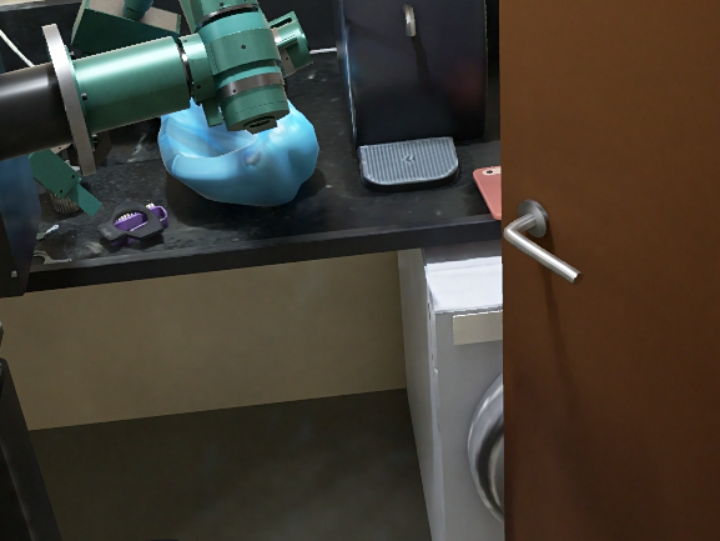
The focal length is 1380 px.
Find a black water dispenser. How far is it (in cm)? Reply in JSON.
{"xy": [418, 76], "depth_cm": 212.7}
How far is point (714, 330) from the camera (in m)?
1.51
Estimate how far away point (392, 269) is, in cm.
287.6
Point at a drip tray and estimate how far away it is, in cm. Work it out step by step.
Pixel: (439, 165)
Edges: (360, 172), (457, 160)
Size in the image = sqrt((457 - 360)^2 + (172 - 160)^2) = 98 px
Real size: about 15.4 cm
Distance from the camera = focal length * real size / size in the image = 1380 * 15.4 / 98 = 216.9 cm
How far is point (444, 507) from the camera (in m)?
2.32
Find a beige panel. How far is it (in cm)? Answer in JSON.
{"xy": [474, 322], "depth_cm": 206.6}
